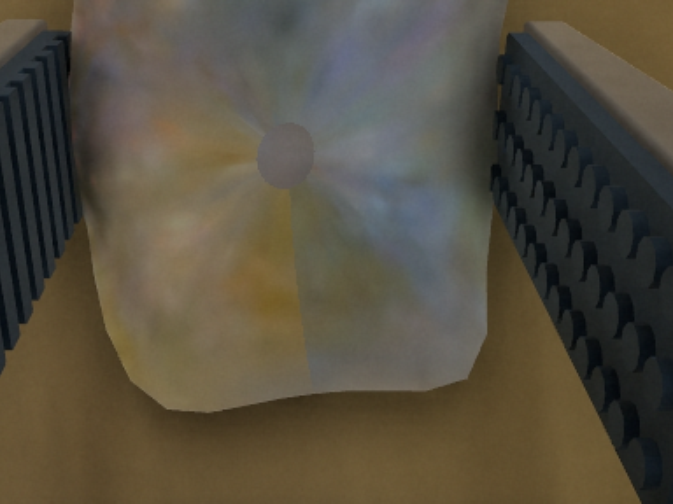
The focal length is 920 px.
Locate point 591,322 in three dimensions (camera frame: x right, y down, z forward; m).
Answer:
(0.019, 0.005, 0.069)

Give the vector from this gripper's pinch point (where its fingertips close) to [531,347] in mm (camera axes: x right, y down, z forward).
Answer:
(31, 28, 20)

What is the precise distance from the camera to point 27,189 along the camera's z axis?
0.08m

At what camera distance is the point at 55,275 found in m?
0.12

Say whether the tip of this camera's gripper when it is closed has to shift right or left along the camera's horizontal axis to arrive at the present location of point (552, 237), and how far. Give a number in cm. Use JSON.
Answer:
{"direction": "right", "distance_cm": 2.4}

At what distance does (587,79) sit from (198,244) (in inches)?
1.66

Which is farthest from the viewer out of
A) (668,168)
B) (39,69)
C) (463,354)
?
(463,354)

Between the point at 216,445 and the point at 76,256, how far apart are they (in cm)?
3.1

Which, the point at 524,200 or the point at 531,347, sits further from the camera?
the point at 531,347

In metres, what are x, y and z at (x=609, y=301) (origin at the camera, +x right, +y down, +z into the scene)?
(0.018, 0.003, 0.062)

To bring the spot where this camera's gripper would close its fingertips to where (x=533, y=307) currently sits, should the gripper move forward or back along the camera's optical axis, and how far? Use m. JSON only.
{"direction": "forward", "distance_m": 0.021}

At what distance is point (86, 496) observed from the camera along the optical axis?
118 millimetres

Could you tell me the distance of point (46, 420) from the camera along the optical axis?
0.389 feet

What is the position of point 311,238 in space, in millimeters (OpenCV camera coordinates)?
(-3, -1, 97)

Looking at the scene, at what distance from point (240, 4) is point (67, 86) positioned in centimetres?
2.0

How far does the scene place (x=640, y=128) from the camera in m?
0.07

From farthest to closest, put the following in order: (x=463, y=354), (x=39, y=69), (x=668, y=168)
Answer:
(x=463, y=354)
(x=39, y=69)
(x=668, y=168)

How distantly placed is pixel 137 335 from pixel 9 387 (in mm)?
29

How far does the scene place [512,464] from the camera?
121 millimetres

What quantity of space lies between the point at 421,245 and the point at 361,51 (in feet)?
0.07

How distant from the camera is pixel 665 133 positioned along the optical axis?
6.4 cm

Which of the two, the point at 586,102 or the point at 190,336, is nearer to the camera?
the point at 586,102

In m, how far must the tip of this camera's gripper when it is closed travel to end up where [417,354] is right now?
0.03

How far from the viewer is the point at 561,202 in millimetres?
76

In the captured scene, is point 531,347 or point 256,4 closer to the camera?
point 256,4

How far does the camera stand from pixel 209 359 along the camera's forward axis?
0.10 metres
